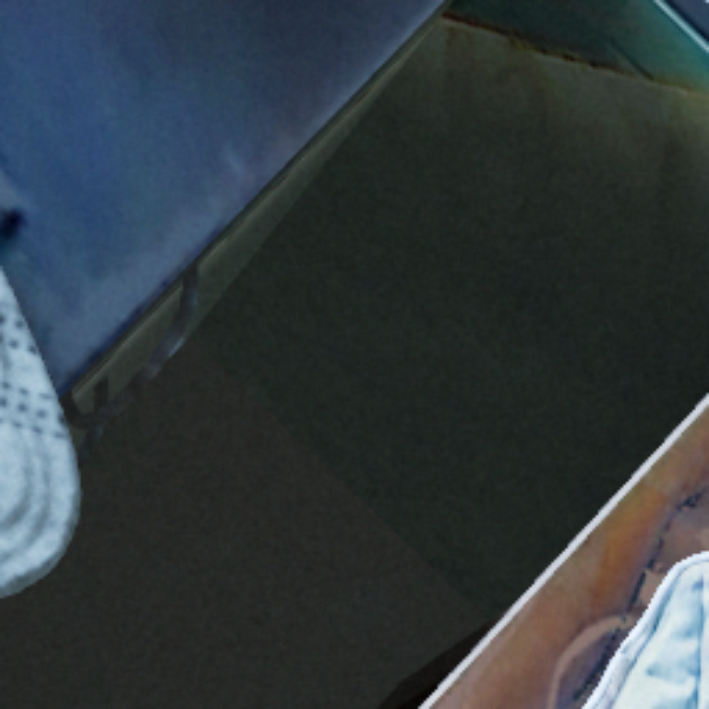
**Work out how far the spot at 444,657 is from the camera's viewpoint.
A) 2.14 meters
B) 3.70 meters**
A)

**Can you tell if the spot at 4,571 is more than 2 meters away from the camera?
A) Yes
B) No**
B)

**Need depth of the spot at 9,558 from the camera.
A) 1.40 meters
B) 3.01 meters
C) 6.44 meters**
A)

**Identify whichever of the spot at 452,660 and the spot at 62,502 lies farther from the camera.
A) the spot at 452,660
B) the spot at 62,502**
A)

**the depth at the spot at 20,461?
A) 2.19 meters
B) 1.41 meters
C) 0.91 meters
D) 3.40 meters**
B)

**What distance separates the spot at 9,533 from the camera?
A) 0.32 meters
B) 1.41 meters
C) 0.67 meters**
B)

